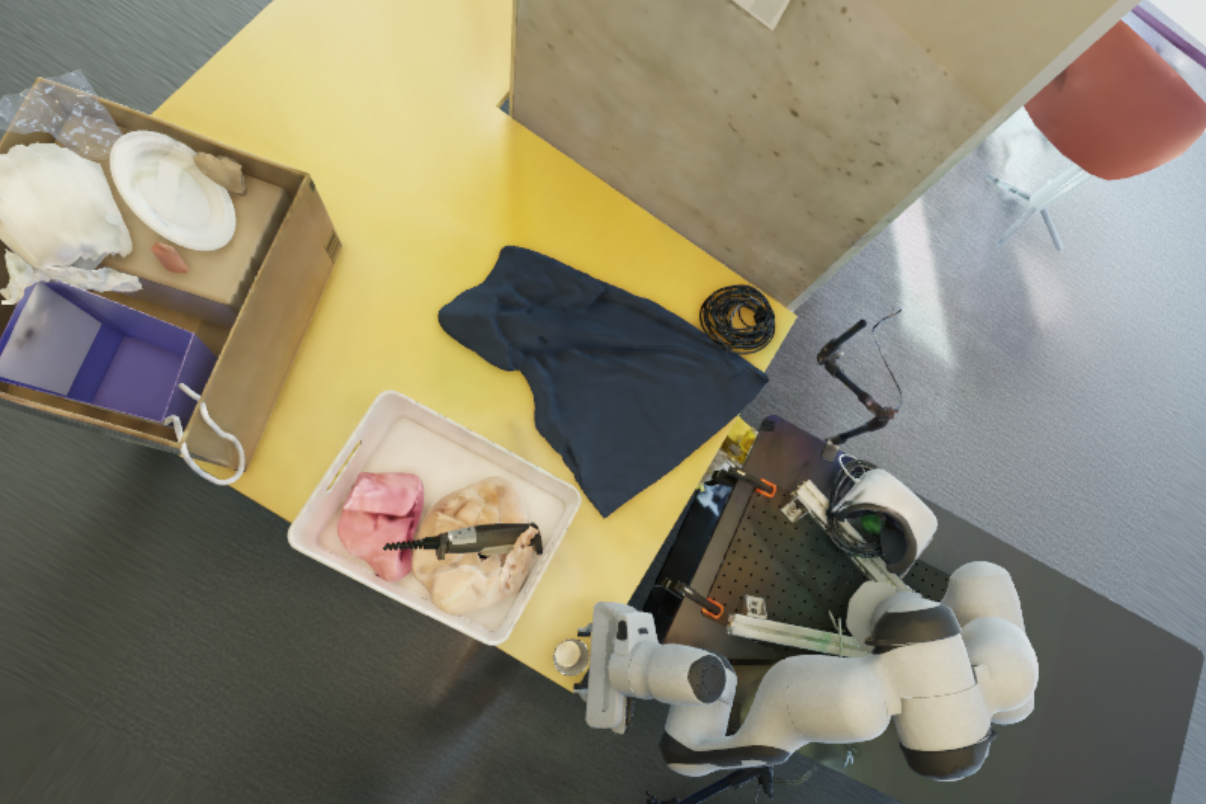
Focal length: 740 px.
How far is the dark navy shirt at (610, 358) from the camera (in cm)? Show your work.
Real size ≈ 55.0 cm
Endpoints: (514, 245), (690, 453)
Size in pixels = √((690 − 514)² + (453 − 245)²) = 272 px
Distance = focal length × real size / size in pixels = 740 × 55.0 / 272 = 149.6 cm
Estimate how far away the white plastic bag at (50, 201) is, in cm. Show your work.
Real size ≈ 22.4 cm
Endpoints: (38, 143), (69, 284)
Size in pixels = √((69 − 38)² + (284 − 143)²) = 144 px
Distance = focal length × real size / size in pixels = 740 × 22.4 / 144 = 115.1 cm
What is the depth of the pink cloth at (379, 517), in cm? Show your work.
Real size ≈ 16.7 cm
Endpoints: (370, 566), (388, 472)
Size in pixels = √((388 − 370)² + (566 − 472)²) = 96 px
Distance = focal length × real size / size in pixels = 740 × 16.7 / 96 = 128.7 cm
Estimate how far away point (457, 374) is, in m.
1.430
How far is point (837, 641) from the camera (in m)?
1.465
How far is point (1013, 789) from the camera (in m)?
1.551
